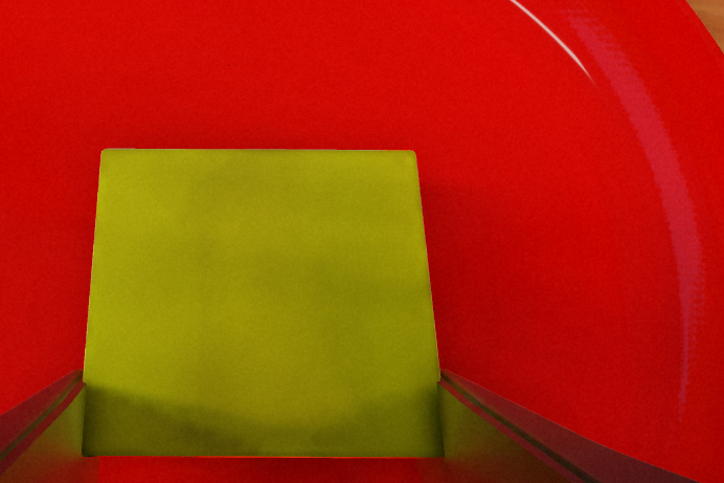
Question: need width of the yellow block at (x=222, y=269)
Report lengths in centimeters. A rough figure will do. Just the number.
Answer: 4

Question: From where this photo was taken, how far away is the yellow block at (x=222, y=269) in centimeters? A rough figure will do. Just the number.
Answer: 11

